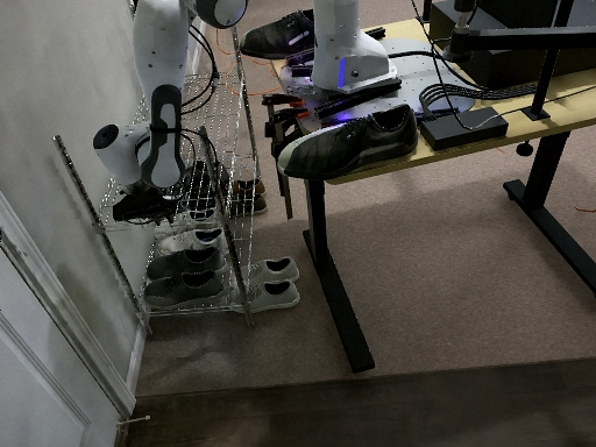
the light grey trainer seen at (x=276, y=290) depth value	6.4 feet
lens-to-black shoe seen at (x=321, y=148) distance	3.5 feet
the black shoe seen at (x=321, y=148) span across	0.3 feet
